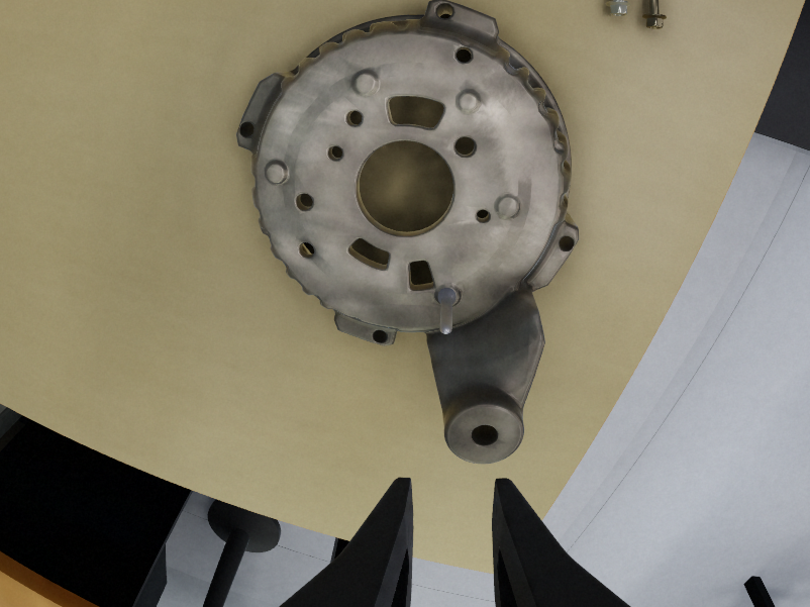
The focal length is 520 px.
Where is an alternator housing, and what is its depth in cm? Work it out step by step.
Pixel: (474, 309)
Edges: (333, 309), (565, 126)
Size in the image = sqrt((565 - 333)^2 + (309 - 126)^2) = 295 px
True size ≈ 11.7 cm
Depth = focal length * true size / size in the image = 520 * 11.7 / 295 = 20.6 cm
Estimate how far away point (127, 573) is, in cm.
49.9
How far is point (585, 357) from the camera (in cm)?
25.9
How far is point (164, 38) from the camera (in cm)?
18.4
